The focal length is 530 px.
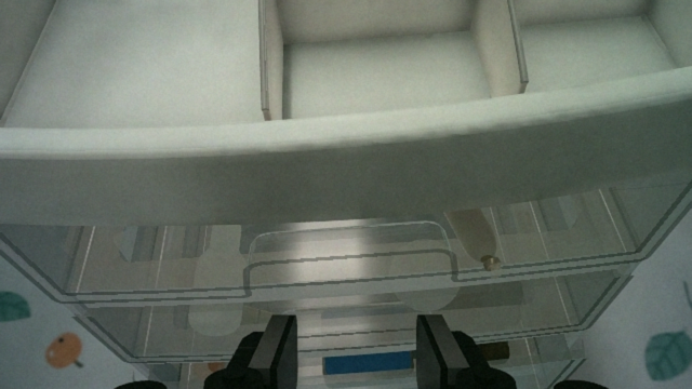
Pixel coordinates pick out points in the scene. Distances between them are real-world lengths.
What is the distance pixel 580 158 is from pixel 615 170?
0.014 meters

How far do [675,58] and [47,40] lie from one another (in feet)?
0.645

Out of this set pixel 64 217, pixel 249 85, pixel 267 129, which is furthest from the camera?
pixel 249 85

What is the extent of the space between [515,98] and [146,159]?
0.267ft

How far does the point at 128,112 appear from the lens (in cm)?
15.4

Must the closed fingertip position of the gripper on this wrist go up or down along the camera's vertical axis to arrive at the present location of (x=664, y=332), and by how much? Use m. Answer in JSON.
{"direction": "down", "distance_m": 0.035}

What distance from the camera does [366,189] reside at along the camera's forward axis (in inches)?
4.94

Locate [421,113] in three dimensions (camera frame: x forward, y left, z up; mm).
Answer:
(114, -16, 17)

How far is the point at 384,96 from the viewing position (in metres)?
0.152

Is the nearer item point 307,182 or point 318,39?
point 307,182

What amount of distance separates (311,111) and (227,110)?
0.080ft

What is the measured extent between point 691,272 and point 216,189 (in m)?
0.323

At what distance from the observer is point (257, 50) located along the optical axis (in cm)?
16.7

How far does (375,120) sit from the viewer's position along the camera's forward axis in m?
0.114

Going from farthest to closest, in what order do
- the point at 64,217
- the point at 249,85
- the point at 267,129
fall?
the point at 249,85, the point at 64,217, the point at 267,129

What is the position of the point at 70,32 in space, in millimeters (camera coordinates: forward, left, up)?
(178, 93, 54)

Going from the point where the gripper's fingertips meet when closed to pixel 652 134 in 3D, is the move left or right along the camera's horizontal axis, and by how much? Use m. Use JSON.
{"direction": "right", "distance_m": 0.068}

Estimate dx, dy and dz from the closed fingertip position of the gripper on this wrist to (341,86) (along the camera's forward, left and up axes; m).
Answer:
(0.006, 0.005, 0.077)

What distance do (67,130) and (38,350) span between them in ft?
0.848

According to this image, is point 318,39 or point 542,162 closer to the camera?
point 542,162

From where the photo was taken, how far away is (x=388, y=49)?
0.164 m

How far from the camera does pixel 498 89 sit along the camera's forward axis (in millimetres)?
141

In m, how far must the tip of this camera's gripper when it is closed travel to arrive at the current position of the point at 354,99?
0.073

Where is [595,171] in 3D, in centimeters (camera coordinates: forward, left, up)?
(13.1, -6.2, 0.6)

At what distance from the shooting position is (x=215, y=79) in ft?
0.525

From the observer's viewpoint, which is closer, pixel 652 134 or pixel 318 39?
pixel 652 134

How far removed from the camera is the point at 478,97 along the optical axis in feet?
0.491
